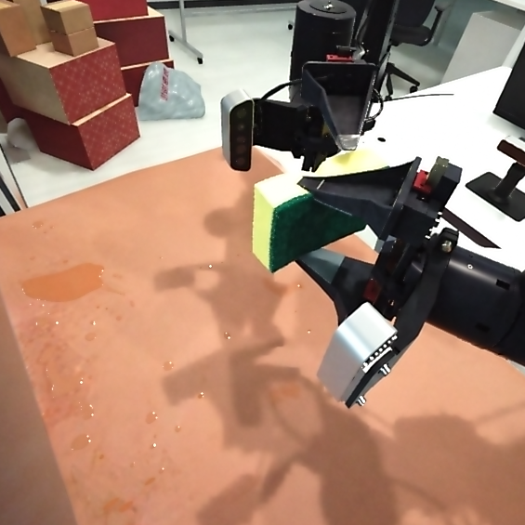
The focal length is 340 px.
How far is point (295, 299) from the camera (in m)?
0.453
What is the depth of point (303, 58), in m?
0.351
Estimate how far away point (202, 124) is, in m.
1.994
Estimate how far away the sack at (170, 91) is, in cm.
196.6
